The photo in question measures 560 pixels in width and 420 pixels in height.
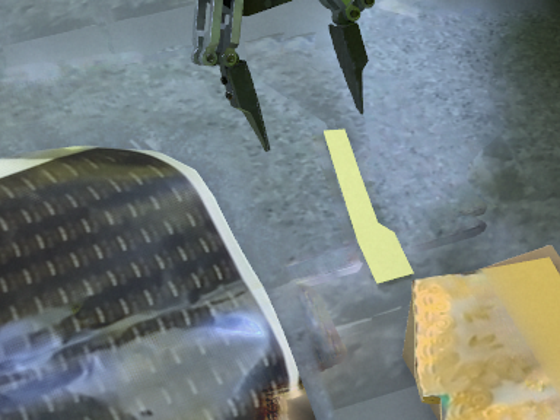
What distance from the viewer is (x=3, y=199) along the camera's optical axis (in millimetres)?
1017

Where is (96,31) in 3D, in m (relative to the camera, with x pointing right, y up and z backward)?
(-0.170, 0.166, -1.151)

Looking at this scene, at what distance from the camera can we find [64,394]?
900 mm

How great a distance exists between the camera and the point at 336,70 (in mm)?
1120

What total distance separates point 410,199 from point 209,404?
0.831 feet

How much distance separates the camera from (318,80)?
1.11m

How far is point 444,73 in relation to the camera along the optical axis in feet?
3.67

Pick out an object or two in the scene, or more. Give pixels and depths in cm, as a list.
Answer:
- yellow strip (378, 239): 99.3 cm
- yellow slab (498, 317): 84.1 cm

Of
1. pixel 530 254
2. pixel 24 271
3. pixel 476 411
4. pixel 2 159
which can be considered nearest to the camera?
pixel 476 411

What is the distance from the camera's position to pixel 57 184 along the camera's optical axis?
102.8cm

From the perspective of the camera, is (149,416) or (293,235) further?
(293,235)

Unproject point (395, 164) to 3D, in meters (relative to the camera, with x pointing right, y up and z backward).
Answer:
(0.098, 0.039, -1.049)

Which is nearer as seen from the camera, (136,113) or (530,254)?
(530,254)

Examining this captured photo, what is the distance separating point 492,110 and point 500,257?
16.2 centimetres

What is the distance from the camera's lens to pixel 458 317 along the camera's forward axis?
0.84 meters

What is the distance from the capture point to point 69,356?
3.022ft

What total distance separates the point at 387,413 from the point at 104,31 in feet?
1.54

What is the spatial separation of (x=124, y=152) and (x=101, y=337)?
188 millimetres
